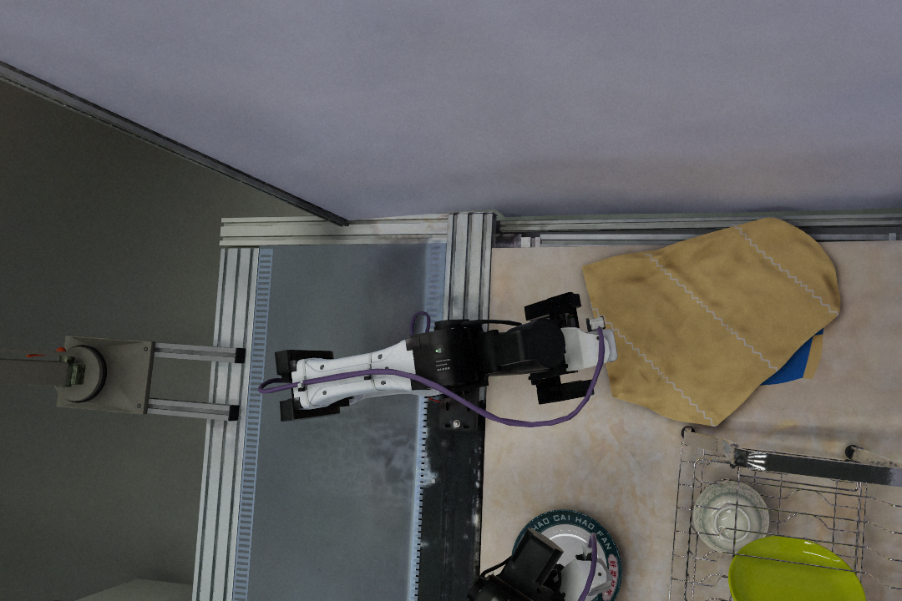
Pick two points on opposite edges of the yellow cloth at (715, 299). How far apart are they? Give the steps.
True span: about 29.6 cm
Opposite edges: (699, 236), (742, 403)
Span in the image = sqrt((742 - 699)^2 + (403 - 236)^2) = 172 px
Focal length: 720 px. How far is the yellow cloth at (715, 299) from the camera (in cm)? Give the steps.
Distance from the camera = focal length * true span / span in the image = 720 * 29.6 / 172 = 123.9 cm
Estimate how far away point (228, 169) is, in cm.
107.7
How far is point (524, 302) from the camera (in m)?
1.337
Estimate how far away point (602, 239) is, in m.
1.337
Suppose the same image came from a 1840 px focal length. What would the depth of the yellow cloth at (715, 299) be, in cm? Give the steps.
Distance from the camera = focal length * true span / span in the image = 1840 * 29.6 / 172 = 316.7 cm
